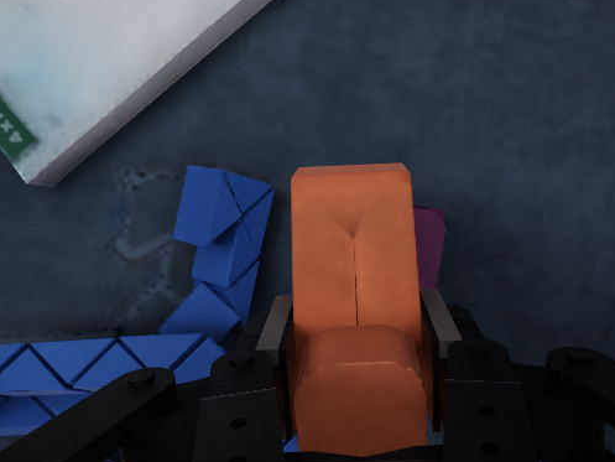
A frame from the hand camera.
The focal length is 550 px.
Please report the distance between the lens and the orange block at (x=340, y=372).
A) 0.07 m
B) 0.19 m
C) 0.04 m
D) 0.11 m
Answer: D
Along the viewing direction, how far away is the spot at (x=108, y=107)?
A) 0.05 m
B) 0.03 m
C) 0.12 m
D) 0.26 m
Answer: D
Give me the depth of the spot at (x=490, y=424).
A) 0.08 m
B) 0.05 m
Answer: A
In this picture, how far from the camera is the spot at (x=365, y=208)?
A) 0.07 m
B) 0.14 m
Answer: B
i need the depth for the spot at (x=439, y=249)
A) 0.15 m
B) 0.07 m
C) 0.23 m
D) 0.11 m
Answer: C
How far is the spot at (x=40, y=388) from me, looking through this camera?
A) 0.21 m
B) 0.14 m
C) 0.09 m
Answer: A
Compute the depth of the spot at (x=344, y=410) in camera coordinates.
A) 0.12 m
B) 0.24 m
C) 0.51 m
Answer: A
